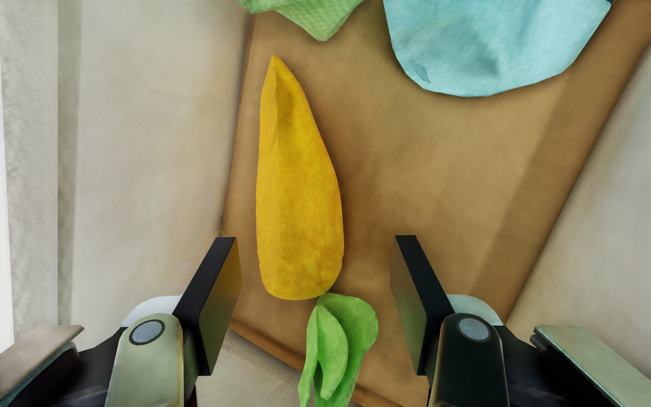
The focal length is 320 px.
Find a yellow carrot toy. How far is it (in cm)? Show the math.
Position in the image: (300, 164)
Opposite edges: (261, 95), (349, 401)
Span in the image = sqrt((349 - 261)^2 + (401 - 95)^2) = 318 px
Actual span ≈ 12.5 cm
Distance = focal length * actual span / span in the image = 320 * 12.5 / 318 = 12.6 cm
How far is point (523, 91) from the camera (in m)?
0.113
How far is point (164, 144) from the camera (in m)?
0.121
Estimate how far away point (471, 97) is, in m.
0.118
